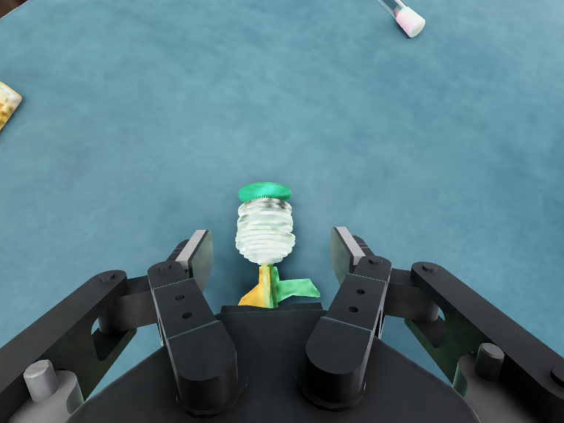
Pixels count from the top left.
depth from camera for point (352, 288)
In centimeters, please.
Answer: Roughly 8.5 cm
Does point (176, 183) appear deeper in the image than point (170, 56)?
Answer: No
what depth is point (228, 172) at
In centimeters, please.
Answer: Roughly 22.9 cm
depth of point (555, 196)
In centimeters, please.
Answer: Roughly 22.9 cm
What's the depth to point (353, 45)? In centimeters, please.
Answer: Roughly 28.9 cm
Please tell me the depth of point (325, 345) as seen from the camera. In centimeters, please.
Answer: Roughly 6.0 cm
